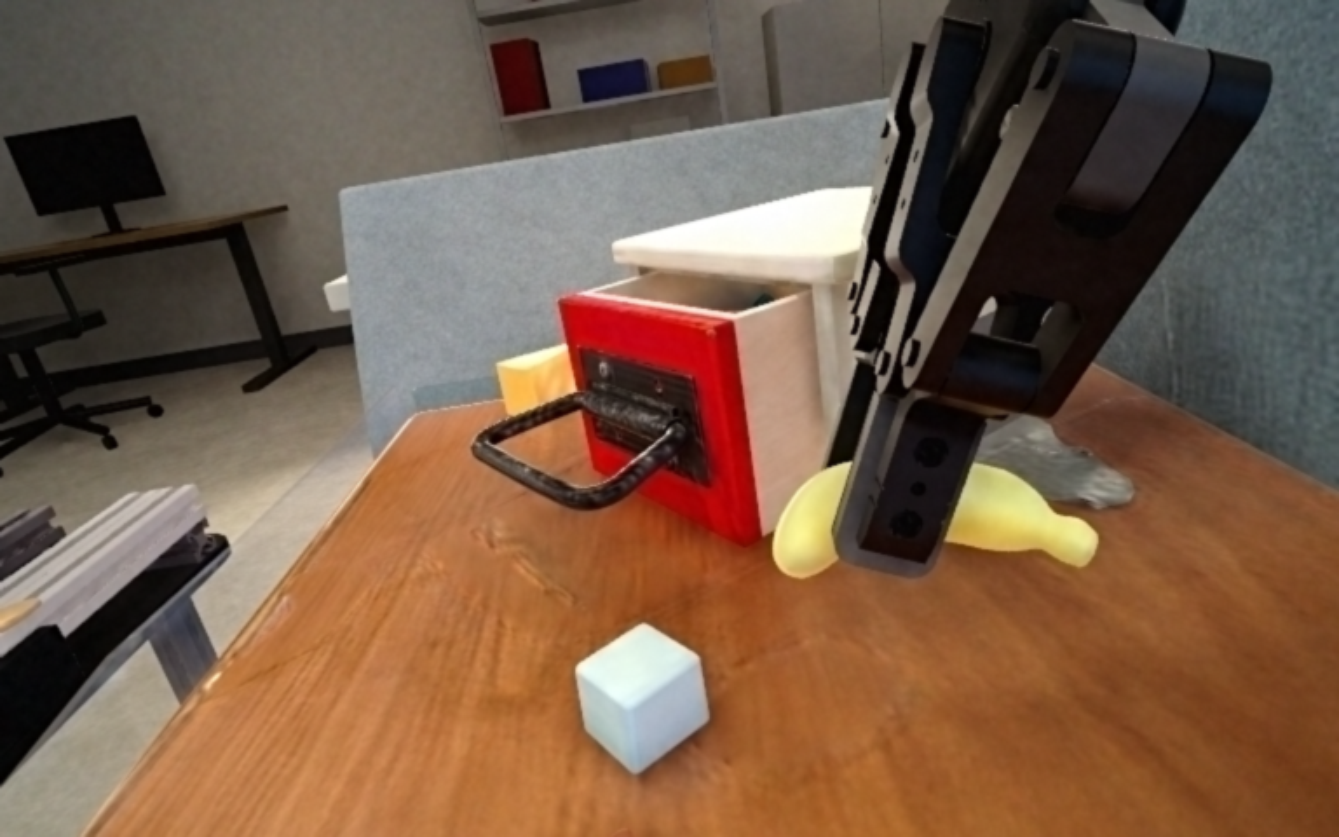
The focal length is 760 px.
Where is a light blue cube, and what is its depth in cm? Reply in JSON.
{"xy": [621, 708], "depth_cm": 18.6}
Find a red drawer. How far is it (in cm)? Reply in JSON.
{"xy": [719, 414], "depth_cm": 26.7}
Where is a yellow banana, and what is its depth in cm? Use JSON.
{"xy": [1006, 501], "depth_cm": 16.7}
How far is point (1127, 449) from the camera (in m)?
0.310
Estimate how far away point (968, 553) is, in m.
0.260
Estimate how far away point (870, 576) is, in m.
0.257
